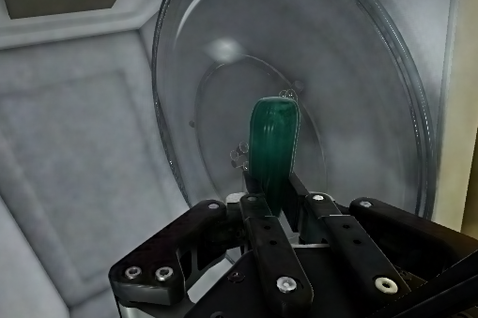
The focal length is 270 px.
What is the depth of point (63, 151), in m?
0.31
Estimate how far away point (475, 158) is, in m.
0.15
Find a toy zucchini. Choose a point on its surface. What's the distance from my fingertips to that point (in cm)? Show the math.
Where the fingertips would meet: at (266, 183), depth ~ 16.9 cm
Toy zucchini: at (275, 160), depth ~ 14.1 cm
Forward = object depth - fingertip depth = 14.1 - 16.9 = -2.8 cm
Right of the fingertips ~ -0.1 cm
Down from the fingertips ~ -1.1 cm
Total distance = sqrt(forward**2 + right**2 + down**2) = sqrt((-2.8)**2 + (-0.1)**2 + (-1.1)**2) = 3.0 cm
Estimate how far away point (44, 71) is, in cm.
28.2
